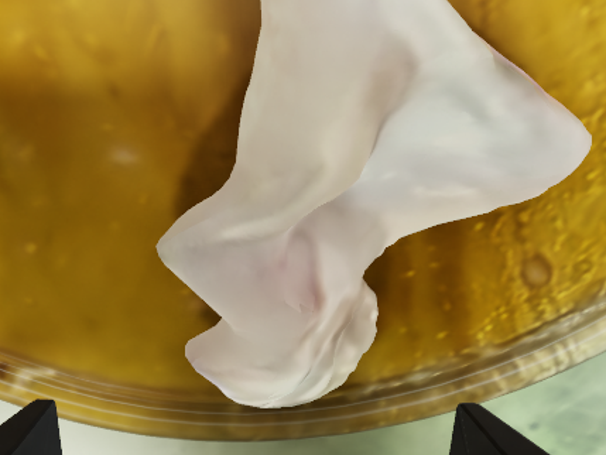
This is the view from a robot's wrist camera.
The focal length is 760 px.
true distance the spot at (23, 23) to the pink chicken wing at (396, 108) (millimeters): 72
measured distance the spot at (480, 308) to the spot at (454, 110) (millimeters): 66
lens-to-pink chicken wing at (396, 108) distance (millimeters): 129
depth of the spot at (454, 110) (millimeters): 127
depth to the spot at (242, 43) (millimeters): 146
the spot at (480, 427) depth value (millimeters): 102
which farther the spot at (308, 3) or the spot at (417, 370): spot at (417, 370)
